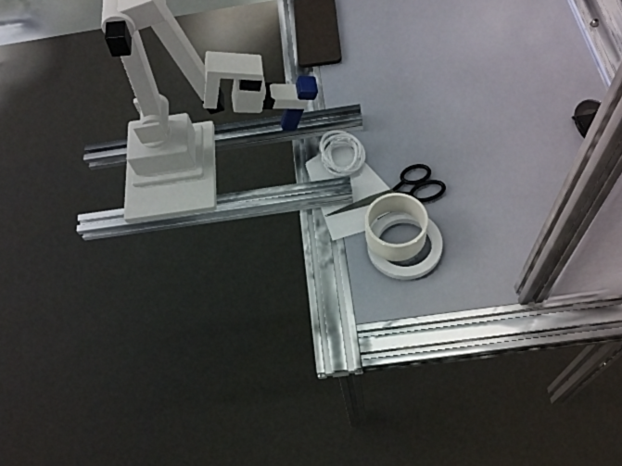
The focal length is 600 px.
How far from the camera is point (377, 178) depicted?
3.012ft

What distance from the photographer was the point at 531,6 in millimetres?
1057

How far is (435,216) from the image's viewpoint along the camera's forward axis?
879 mm

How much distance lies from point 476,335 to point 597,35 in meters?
0.572

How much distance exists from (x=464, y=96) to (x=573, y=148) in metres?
0.184

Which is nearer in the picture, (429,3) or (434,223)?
(434,223)

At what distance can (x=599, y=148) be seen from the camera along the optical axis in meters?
0.508

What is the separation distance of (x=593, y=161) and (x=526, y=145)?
1.357ft

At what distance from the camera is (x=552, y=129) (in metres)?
0.931

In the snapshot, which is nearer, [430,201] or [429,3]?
[430,201]

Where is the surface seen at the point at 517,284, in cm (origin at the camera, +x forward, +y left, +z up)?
(79.4, -27.0, -6.8)

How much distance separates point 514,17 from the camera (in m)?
1.049

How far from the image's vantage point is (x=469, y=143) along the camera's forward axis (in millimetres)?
934

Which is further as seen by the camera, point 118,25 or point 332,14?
point 332,14

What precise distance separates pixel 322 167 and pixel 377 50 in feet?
0.840

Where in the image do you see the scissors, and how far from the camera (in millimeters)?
(362, 203), 895 millimeters

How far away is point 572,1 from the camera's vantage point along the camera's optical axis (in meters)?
1.042

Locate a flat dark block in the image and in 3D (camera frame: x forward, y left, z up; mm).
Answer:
(316, 34), at (1064, -10, 347)

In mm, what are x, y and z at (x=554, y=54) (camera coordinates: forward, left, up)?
(1000, -398, 292)
